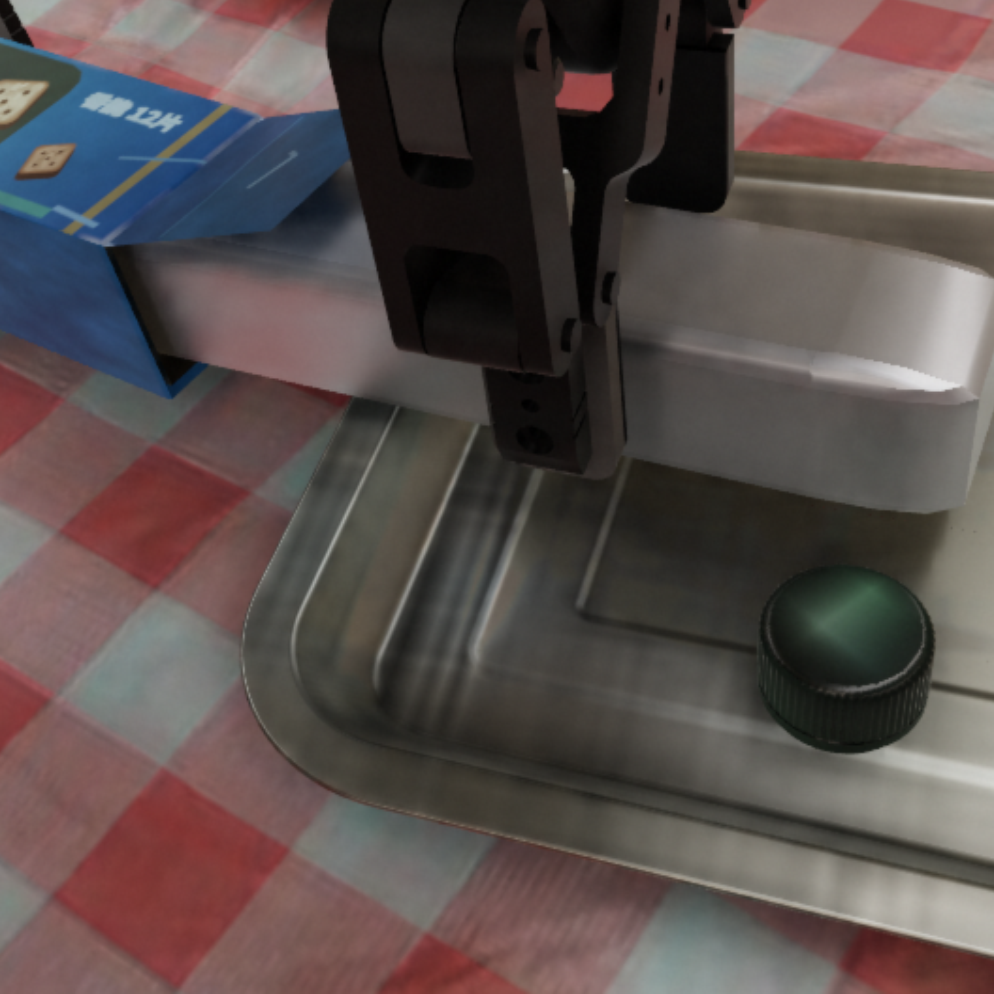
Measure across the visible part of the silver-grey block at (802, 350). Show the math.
Physical span ≈ 4.8 cm
Opposite edges: (779, 490), (822, 233)
Span in pixels = √((822 − 779)² + (490 − 233)²) = 261 px
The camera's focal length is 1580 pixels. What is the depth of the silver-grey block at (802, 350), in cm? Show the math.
Depth = focal length × physical span ÷ span in pixels = 1580 × 4.8 ÷ 261 = 29.1 cm
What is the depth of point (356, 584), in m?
0.307
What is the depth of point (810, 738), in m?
0.276
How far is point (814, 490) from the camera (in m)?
0.290
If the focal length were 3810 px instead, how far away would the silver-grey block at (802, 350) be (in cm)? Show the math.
Depth = focal length × physical span ÷ span in pixels = 3810 × 4.8 ÷ 261 = 70.1 cm
